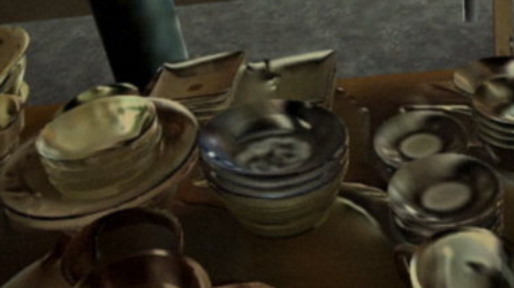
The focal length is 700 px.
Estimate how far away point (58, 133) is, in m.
0.687
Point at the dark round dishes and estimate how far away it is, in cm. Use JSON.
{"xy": [275, 143], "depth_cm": 66.5}
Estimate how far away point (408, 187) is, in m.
0.612
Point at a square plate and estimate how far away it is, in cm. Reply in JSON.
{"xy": [180, 82], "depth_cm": 84.8}
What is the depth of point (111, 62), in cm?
137.0
